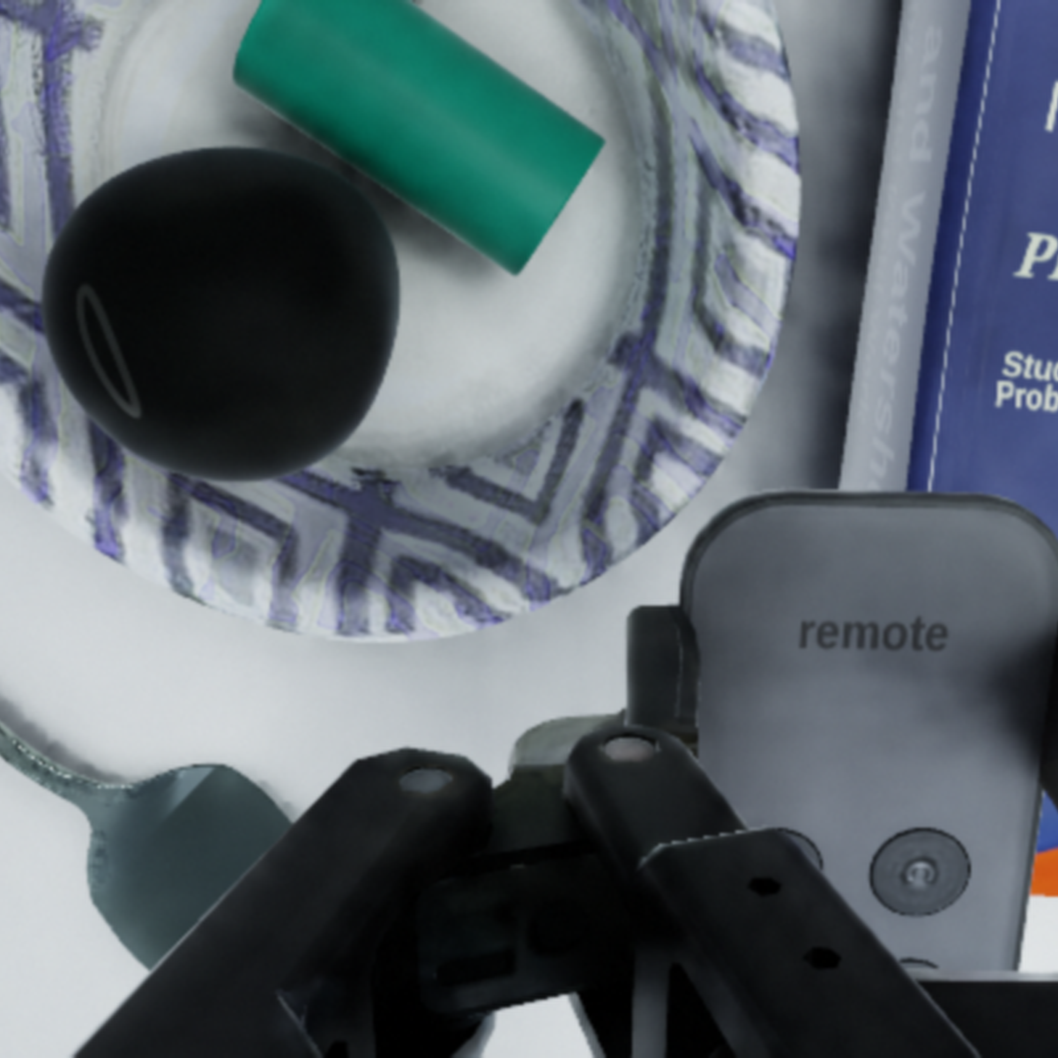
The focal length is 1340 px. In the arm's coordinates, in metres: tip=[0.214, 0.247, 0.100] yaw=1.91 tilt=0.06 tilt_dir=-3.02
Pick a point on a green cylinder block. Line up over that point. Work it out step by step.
Green cylinder block: pixel (519, 149)
Where the gripper would land: (760, 473)
Error right in the image ≈ -0.047 m
Error up in the image ≈ 0.062 m
Image right, in the arm's axes = (cos(yaw), sin(yaw)) = (cos(1.91), sin(1.91)) = (-0.333, 0.943)
Image up, in the arm's axes = (-sin(yaw), cos(yaw)) = (-0.943, -0.333)
Move = error right × image right + error up × image up = -0.047 × (-0.333, 0.943) + 0.062 × (-0.943, -0.333) = (-0.043, -0.065) m
Goal = tip + move = (0.214, 0.247) + (-0.043, -0.065) = (0.171, 0.182) m
Distance to move = √((-0.043)² + (-0.065)²) = 0.078 m
Lined up before the move (within 0.02 m)? 0.078 ≥ 0.02, so no
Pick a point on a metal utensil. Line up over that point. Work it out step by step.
Metal utensil: pixel (152, 837)
Where the gripper would land: (760, 473)
Error right in the image ≈ -0.127 m
Error up in the image ≈ -0.081 m
Image right, in the arm's axes = (cos(yaw), sin(yaw)) = (cos(1.91), sin(1.91)) = (-0.333, 0.943)
Image up, in the arm's axes = (-sin(yaw), cos(yaw)) = (-0.943, -0.333)
Move = error right × image right + error up × image up = -0.127 × (-0.333, 0.943) + (-0.081) × (-0.943, -0.333) = (0.119, -0.093) m
Goal = tip + move = (0.214, 0.247) + (0.119, -0.093) = (0.333, 0.154) m
Distance to move = √(0.119² + (-0.093)²) = 0.151 m
Lined up before the move (within 0.02 m)? 0.151 ≥ 0.02, so no
